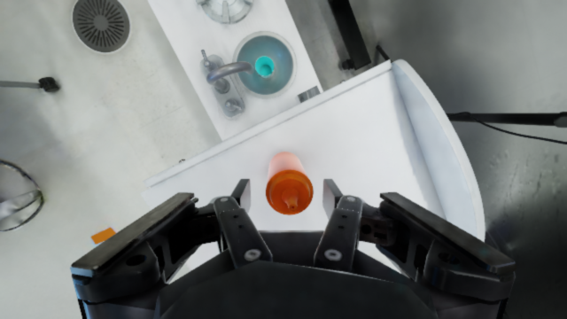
Input: How much more distant than the orange bottle at <289, 169> is the teal cup at <267, 63>? Report lengths in mm. Tell me briefly.
Output: About 462 mm.
Input: Give the depth of the spot at <163, 182> relative to the camera. Report lengths in mm. Tell me briefly.
Output: About 251 mm.
Input: Estimate how far the faucet at <213, 75> lies from the white panel at <455, 167> in the physical scene. Report lengths in mm. Tell me briefly.
Output: ~408 mm
Input: Taking depth into account, what's the distance between the teal cup at <267, 63> and the orange bottle at <289, 169>? Report lengths in mm. Tell me briefly.
Output: Approximately 537 mm.
